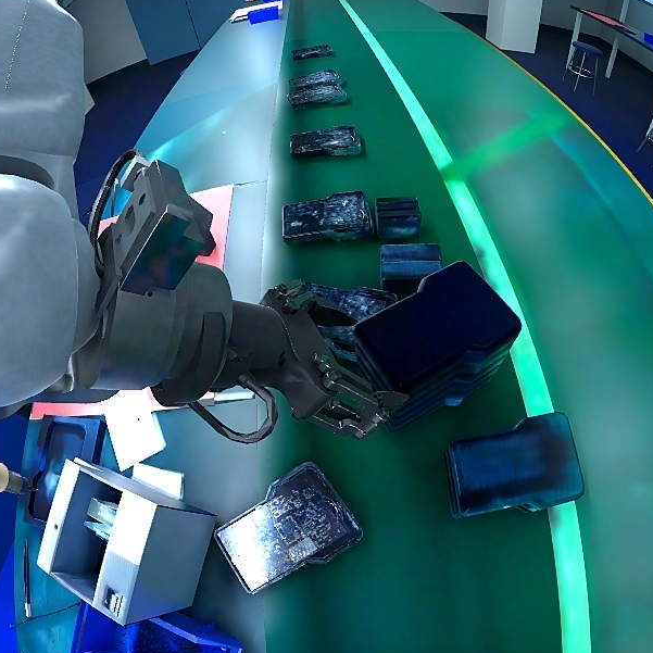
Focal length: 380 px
[request] Measure the straight-line distance from the blue screw bin near (96, 626) to the dark circuit board near (333, 217).
[reply] approx 67.6 centimetres
[request] Of the two, the shell near (423, 347) and the dark circuit board near (333, 217), which one is farther back?
[reply] The dark circuit board is farther.
[request] depth of the box-shaped machine near (124, 559)
[reply] Maybe 24.7 centimetres.
[request] Distance of the surface at (618, 392) from camera < 20 centimetres?
[reply] No.
[request] Quick check: how far is the surface at (567, 461) from the box-shaped machine near (124, 559)?
[reply] About 44.1 centimetres, straight-line.
[request] Could you estimate how much farther the surface at (305, 184) is from the camera than the blue screw bin near (96, 626)?
[reply] The surface at (305, 184) sits 40.9 centimetres further back.
